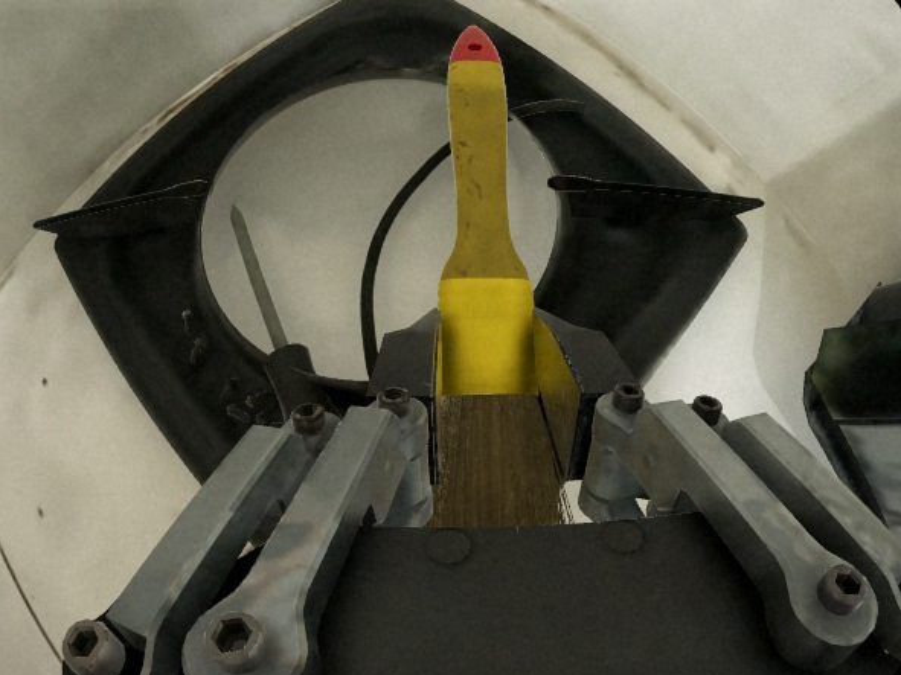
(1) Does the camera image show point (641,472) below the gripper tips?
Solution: Yes
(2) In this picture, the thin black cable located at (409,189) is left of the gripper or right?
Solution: Left
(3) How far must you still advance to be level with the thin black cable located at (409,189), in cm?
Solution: 4.7 centimeters
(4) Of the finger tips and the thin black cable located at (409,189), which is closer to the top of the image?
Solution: The thin black cable located at (409,189)
